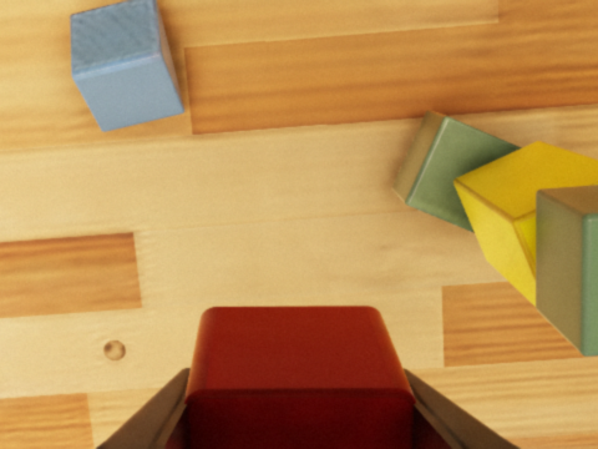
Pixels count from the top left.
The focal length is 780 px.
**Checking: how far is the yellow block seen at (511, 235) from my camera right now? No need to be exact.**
19 centimeters

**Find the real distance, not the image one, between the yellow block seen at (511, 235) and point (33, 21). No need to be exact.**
17 centimeters

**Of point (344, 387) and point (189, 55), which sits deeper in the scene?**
Point (189, 55)

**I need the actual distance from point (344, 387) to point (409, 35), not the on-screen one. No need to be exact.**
18 centimeters

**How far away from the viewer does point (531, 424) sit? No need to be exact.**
29 centimeters

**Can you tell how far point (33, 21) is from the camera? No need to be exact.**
25 centimeters

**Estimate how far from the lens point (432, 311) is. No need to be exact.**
28 centimeters

